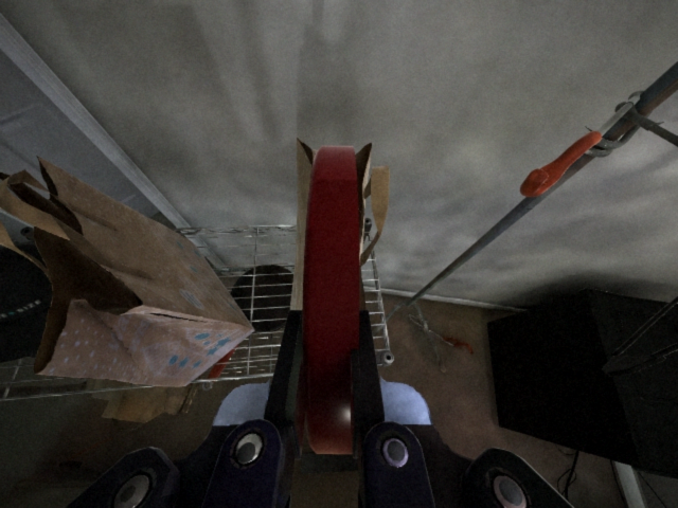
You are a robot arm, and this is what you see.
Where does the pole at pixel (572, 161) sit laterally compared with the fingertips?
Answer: Right 263 mm
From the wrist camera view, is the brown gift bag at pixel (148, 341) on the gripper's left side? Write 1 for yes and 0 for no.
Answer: 1
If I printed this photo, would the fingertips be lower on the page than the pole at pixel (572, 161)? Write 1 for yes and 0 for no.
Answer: 1
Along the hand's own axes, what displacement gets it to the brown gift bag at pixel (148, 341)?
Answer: Left 286 mm, down 228 mm and forward 194 mm
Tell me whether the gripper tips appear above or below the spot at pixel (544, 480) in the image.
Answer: Above
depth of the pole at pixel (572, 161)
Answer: Around 273 mm
